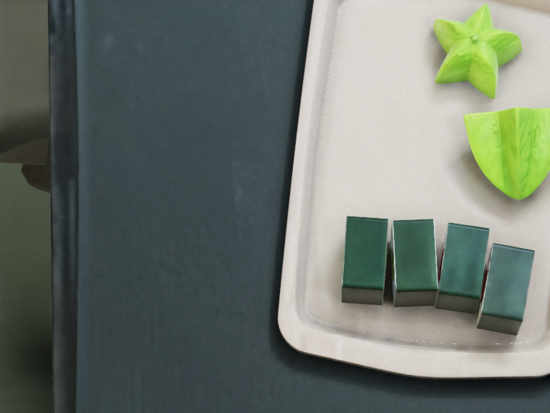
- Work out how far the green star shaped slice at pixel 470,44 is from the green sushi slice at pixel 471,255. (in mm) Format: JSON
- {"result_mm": 115}
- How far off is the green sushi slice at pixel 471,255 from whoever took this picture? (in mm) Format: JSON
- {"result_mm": 1012}
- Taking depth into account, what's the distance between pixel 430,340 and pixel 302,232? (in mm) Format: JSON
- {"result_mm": 86}
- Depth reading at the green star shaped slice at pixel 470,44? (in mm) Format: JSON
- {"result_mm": 1051}
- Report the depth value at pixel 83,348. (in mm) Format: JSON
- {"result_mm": 1045}
